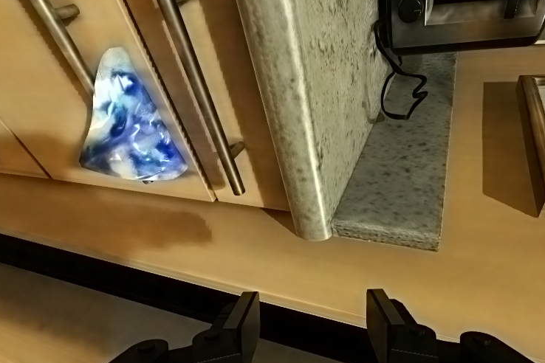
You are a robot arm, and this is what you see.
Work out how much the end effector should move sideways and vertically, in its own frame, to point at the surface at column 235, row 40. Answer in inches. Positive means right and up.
[-2.3, 6.4]
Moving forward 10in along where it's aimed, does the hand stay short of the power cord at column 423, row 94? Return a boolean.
false
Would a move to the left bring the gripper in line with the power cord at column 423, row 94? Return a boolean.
false
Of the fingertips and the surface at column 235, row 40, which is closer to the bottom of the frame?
the fingertips
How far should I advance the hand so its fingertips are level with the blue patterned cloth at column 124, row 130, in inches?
6.9
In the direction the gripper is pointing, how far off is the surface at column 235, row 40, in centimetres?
11.7
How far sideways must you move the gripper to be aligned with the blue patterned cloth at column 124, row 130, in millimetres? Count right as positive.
-178
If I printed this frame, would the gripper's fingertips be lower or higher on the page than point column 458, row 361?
higher
